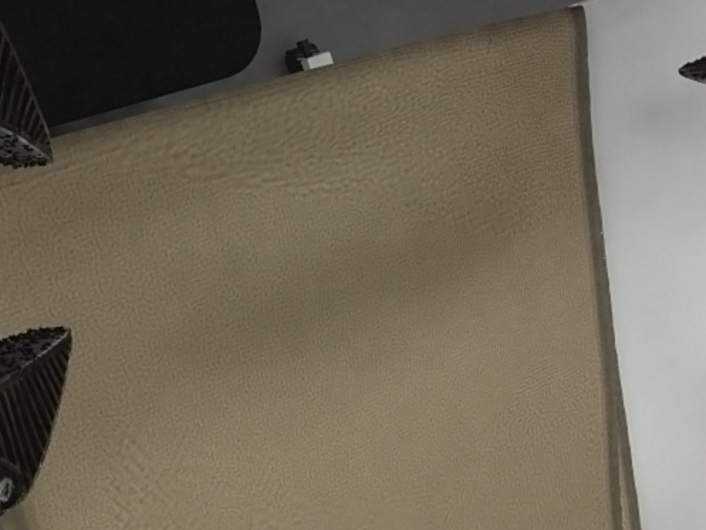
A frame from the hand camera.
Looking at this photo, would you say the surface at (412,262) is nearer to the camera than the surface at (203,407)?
no
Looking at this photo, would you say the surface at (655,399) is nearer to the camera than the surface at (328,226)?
no
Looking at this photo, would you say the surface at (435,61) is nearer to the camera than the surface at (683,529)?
yes
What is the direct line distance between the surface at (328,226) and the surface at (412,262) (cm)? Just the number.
5.0
